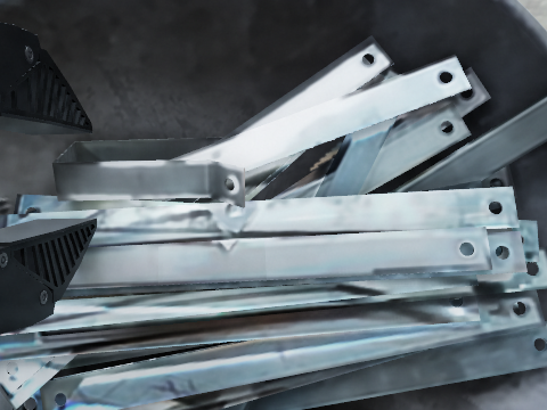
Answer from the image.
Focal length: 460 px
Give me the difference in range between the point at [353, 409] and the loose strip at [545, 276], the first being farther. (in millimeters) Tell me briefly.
About 42 mm further away.

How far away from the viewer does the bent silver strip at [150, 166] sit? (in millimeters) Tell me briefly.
209 mm from the camera.

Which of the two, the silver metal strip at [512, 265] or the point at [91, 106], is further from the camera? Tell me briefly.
Looks like the point at [91, 106].

